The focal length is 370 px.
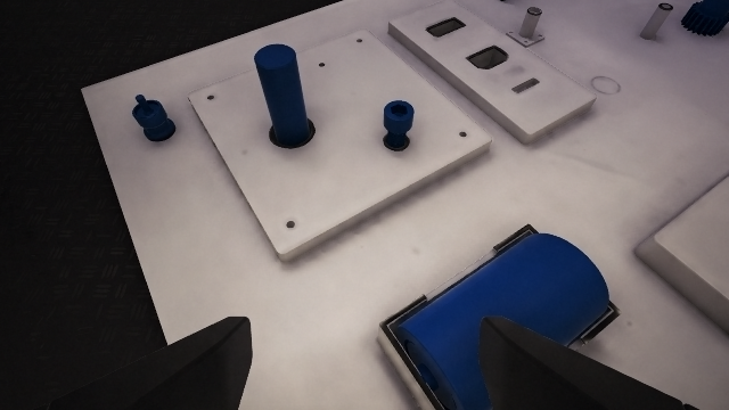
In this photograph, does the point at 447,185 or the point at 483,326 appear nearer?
the point at 483,326

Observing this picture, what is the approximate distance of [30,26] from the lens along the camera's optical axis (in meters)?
0.252

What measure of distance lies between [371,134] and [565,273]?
0.330 feet

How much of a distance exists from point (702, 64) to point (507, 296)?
22.0 centimetres

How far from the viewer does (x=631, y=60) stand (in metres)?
0.218

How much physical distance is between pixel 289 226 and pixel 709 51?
26.8 cm

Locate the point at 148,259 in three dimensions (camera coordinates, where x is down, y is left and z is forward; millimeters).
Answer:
(22, 86, 148)

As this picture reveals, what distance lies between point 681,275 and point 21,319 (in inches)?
9.77

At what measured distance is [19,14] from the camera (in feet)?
0.857

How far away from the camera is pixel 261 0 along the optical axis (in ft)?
0.887

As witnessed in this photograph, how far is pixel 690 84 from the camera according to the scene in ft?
0.676

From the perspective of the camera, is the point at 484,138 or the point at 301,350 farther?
the point at 484,138

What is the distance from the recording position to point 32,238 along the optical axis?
0.162m

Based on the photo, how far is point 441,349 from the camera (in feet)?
0.319

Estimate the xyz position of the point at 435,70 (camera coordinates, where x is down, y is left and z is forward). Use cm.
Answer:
(-7.7, -4.0, 21.0)

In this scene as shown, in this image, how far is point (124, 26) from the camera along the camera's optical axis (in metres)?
0.252

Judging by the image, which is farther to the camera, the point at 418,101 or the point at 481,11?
the point at 481,11

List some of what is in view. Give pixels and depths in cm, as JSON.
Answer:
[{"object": "blue peg", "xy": [273, 76], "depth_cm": 14.1}, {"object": "small blue fastener", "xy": [393, 124], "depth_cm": 15.6}]
